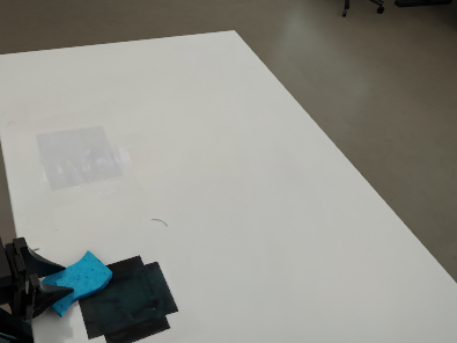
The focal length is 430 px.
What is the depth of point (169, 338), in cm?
71.3
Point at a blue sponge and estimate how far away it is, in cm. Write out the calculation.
Position in the image: (85, 283)
Endpoints: (66, 267), (86, 296)
Span in the image = sqrt((86 - 66)^2 + (296 - 267)^2) = 35 px
Physical span ≈ 6.4 cm
Depth = focal length * physical span / span in the image = 430 * 6.4 / 35 = 78.6 cm
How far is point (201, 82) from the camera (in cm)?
123.5
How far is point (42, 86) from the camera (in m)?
1.135
